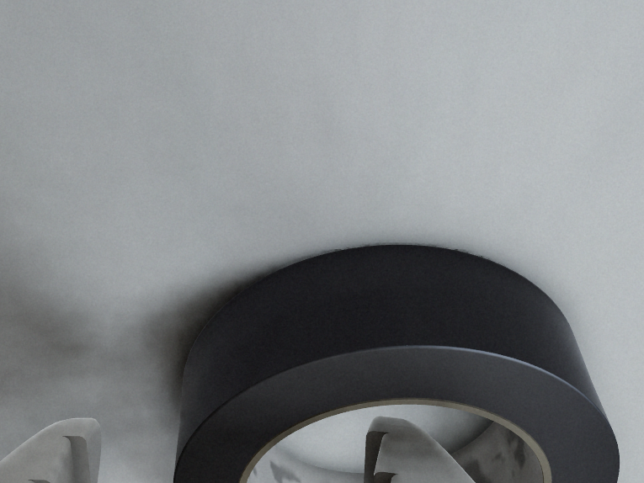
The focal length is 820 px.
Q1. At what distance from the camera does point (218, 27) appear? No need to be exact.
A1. 3 inches

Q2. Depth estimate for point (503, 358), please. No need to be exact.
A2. 4 inches

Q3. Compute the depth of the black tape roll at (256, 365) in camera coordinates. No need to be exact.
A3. 4 inches

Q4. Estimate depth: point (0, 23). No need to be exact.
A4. 3 inches

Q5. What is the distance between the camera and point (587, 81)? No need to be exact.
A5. 4 inches

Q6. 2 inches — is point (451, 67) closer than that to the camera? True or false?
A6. false

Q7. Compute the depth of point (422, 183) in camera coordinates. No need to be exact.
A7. 4 inches

